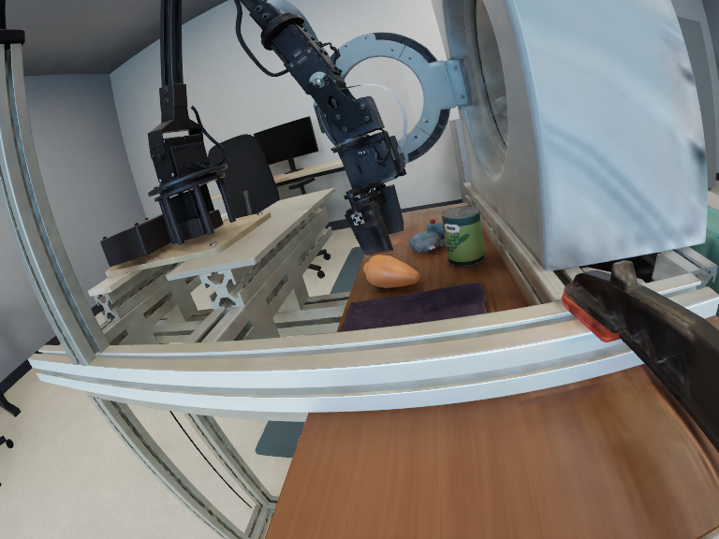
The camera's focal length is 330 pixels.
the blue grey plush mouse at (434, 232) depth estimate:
42.7 cm.
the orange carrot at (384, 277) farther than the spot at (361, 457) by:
16.7 cm.
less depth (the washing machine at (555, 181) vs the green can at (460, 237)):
The washing machine.
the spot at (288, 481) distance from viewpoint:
15.5 cm.
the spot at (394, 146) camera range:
28.8 cm.
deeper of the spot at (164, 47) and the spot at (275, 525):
The spot at (164, 47).
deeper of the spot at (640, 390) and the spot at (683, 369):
The spot at (640, 390).
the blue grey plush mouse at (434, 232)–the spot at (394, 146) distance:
16.7 cm.
